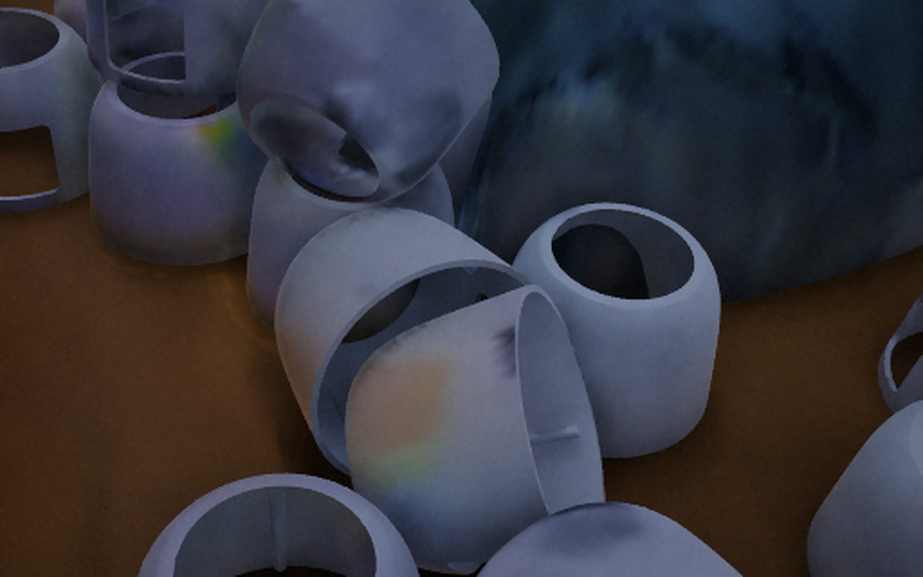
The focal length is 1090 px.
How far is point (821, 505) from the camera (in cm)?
28.8
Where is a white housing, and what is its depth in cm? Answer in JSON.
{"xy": [667, 392], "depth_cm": 29.1}
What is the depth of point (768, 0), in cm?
32.6
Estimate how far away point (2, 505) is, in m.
0.274
